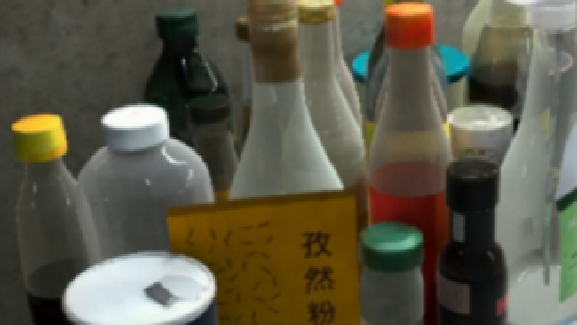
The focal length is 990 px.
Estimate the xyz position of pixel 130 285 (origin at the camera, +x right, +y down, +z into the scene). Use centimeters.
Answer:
(-9.0, 7.0, 56.3)

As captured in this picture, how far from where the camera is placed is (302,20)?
665 millimetres

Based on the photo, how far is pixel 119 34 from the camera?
0.758 metres

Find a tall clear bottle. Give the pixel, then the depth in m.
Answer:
(272, 142), 0.606 m

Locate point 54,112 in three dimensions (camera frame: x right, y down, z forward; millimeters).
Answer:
(-177, -38, 745)

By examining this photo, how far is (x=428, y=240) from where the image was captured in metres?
0.675

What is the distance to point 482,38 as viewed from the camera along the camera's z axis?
0.799m

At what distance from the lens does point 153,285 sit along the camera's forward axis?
56.0 cm

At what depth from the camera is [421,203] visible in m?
0.662

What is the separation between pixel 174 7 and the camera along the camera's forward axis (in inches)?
29.44

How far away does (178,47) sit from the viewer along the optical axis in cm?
73.4
